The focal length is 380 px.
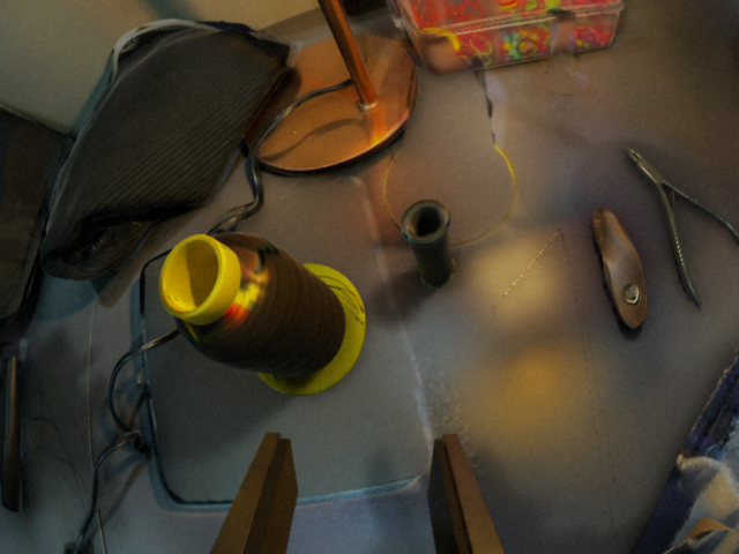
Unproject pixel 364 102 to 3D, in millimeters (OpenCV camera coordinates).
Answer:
(-3, -113, 228)

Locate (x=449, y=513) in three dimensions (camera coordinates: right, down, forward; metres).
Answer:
(0.018, 0.052, 0.071)

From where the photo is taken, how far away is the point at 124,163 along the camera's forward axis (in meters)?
0.213

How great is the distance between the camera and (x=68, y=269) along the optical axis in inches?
8.55

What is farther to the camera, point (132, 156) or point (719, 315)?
point (132, 156)

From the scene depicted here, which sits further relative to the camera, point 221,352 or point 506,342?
point 506,342

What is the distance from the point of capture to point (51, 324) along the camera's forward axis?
0.903ft

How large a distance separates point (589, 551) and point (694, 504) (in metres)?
0.059

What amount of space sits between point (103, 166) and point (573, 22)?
0.337 metres

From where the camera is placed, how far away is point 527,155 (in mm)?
201

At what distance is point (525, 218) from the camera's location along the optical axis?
0.626 ft

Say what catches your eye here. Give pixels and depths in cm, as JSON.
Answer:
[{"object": "dark cord", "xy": [82, 537], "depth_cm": 18.9}, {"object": "silver nippers", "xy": [650, 178], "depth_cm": 17.1}, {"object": "small thread spool", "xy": [425, 217], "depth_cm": 15.5}, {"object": "dark ribbed fabric", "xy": [161, 155], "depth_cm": 22.2}]

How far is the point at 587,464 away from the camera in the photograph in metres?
0.146

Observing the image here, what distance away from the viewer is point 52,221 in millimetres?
209

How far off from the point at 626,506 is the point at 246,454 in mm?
205

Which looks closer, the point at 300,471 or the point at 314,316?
the point at 314,316

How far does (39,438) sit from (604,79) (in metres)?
0.563

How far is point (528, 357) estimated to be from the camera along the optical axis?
0.170 metres
